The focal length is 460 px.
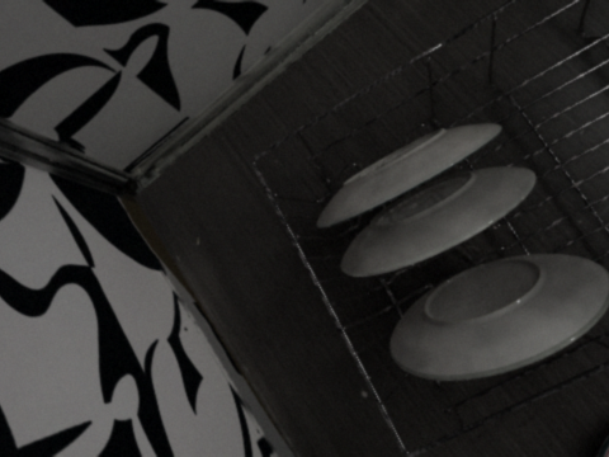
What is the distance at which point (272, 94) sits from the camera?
63.4 centimetres

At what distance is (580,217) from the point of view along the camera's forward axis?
20.52 inches

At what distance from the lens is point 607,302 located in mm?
363

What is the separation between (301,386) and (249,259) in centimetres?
17.2

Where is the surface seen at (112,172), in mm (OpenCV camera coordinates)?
(-285, -84, 675)

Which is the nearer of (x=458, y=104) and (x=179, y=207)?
(x=458, y=104)

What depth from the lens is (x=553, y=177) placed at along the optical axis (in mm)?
534

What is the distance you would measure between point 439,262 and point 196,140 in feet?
1.225

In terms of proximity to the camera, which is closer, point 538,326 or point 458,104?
point 538,326

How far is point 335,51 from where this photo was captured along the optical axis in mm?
620

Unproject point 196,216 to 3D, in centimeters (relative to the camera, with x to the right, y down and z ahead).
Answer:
(-15.0, -1.7, 63.4)

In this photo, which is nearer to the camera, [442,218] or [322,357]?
[442,218]

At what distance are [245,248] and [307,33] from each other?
0.329 meters

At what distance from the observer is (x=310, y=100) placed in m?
0.619

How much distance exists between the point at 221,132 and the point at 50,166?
8.74 inches

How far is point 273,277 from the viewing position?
59.5cm

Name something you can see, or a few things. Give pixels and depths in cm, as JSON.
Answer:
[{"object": "metal wire dish rack", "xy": [589, 206], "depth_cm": 49.4}, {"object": "white plate", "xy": [432, 147], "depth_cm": 40.8}]

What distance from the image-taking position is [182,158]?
2.143 feet
